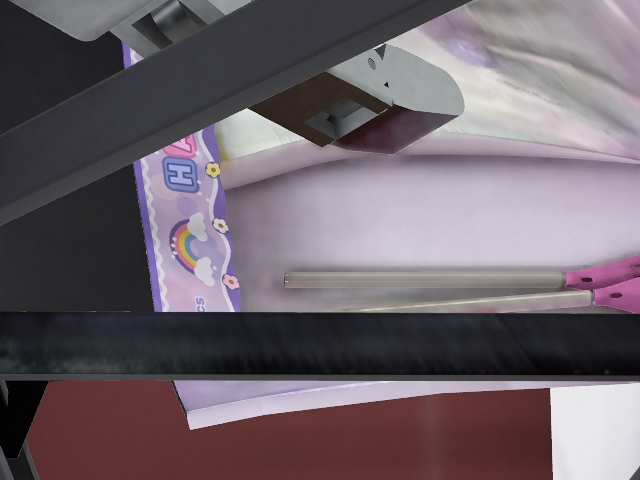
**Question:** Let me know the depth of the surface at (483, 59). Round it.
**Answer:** 126 centimeters.

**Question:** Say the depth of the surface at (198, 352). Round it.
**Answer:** 109 centimeters.

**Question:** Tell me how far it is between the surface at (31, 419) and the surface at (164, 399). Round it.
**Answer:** 80 centimeters.

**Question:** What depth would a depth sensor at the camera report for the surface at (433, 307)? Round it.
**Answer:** 127 centimeters.

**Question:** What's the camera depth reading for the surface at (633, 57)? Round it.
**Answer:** 127 centimeters.

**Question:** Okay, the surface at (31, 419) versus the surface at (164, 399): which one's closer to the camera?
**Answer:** The surface at (31, 419).

